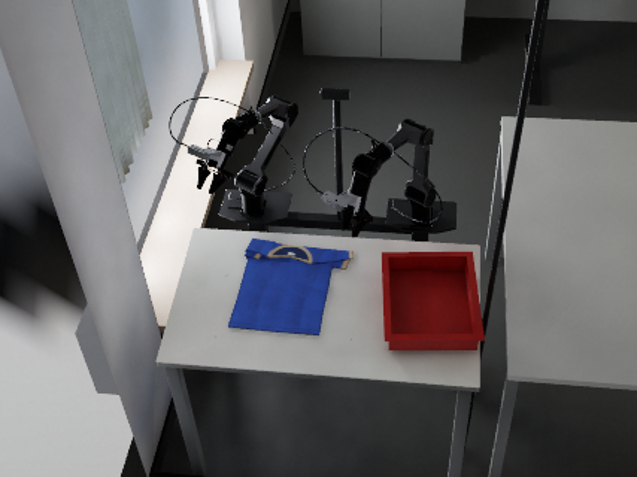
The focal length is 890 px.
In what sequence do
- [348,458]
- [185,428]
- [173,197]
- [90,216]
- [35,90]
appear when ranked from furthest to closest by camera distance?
1. [173,197]
2. [348,458]
3. [185,428]
4. [90,216]
5. [35,90]

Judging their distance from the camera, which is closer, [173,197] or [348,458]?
[348,458]

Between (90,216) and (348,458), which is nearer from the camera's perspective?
(90,216)

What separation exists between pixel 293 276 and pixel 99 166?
0.75 m

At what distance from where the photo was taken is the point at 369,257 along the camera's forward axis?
3.00 meters

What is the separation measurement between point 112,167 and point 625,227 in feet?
5.60

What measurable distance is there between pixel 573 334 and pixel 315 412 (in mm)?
1150

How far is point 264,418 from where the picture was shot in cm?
345.2

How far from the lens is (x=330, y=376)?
266.2cm

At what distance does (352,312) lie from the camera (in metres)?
2.83

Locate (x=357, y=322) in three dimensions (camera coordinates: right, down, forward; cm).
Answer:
(12.2, 26.4, 279.8)

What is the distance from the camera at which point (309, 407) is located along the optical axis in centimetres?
347.8

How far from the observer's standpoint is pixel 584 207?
310.8cm

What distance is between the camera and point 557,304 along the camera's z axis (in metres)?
2.80

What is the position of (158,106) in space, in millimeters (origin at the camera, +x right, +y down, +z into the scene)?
(-659, -545, 3688)

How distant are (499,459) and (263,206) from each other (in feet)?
3.91

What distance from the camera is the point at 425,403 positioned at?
3.47 meters
